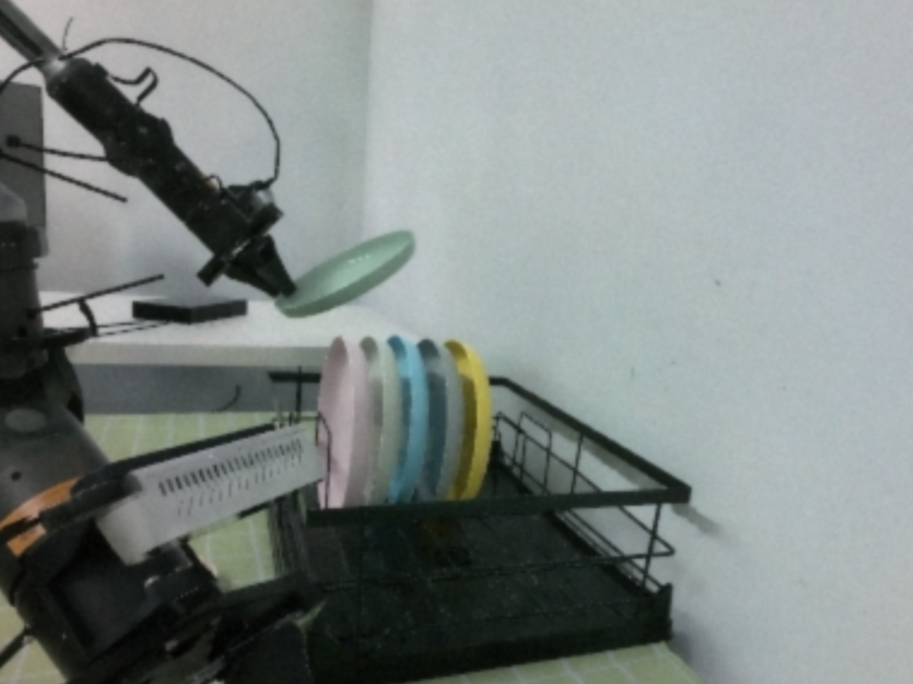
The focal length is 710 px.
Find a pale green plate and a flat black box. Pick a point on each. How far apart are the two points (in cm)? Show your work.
Pale green plate: at (328, 290), depth ≈ 85.3 cm
Flat black box: at (181, 307), depth ≈ 127.6 cm
Gap across the image ≈ 37.3 cm
Depth gap = 127.6 − 85.3 = 42.3 cm
Total distance = √(gap across the image² + depth gap²) = √(37.3² + 42.3²) = 56.4 cm
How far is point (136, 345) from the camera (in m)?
1.08
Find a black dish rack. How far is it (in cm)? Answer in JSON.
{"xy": [596, 499], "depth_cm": 52.0}
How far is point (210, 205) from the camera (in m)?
0.81
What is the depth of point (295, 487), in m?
0.27
